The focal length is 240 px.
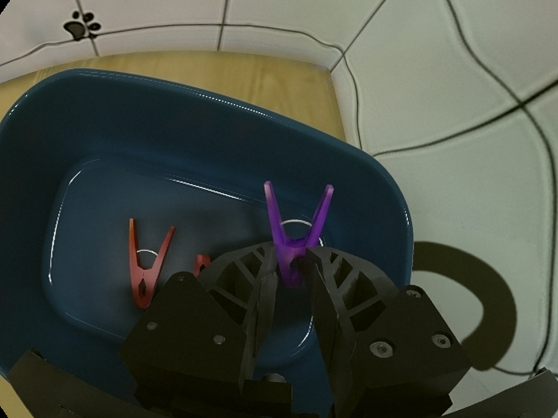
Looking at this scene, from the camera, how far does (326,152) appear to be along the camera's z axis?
118 millimetres

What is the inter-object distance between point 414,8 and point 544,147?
4.71 inches

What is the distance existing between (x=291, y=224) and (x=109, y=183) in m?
0.13

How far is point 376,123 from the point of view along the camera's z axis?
6.73 inches

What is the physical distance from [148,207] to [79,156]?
0.213 ft

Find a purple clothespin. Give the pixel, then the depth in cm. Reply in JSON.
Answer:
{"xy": [276, 225], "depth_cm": 10.9}

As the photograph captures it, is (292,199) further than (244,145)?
Yes

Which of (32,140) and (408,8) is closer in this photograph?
(32,140)

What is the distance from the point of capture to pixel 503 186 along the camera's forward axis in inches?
2.90

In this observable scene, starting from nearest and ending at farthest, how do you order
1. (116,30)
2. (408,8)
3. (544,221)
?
(544,221) → (408,8) → (116,30)

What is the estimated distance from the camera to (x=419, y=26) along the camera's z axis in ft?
0.34

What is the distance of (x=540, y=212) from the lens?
0.183ft

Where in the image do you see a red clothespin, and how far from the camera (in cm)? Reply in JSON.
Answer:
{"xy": [144, 273], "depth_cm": 12.8}

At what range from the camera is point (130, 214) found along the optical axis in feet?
0.46

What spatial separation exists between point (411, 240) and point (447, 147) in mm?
56

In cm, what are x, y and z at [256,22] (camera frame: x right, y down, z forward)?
(-2.1, -15.4, 15.9)

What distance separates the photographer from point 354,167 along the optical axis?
0.12 meters

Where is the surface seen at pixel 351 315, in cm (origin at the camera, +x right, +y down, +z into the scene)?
(1.9, 2.9, 5.9)

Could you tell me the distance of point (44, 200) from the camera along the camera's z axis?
0.349 ft
